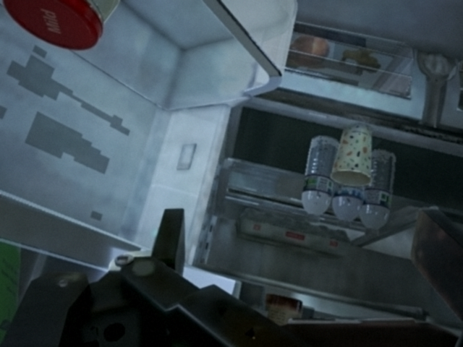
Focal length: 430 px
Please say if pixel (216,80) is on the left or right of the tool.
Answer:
Left
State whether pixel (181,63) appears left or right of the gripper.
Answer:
Left
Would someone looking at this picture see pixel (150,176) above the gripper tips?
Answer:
Yes
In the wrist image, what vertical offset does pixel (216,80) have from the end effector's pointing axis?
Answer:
Up: 0.5 inches
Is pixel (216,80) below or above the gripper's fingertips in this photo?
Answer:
Above
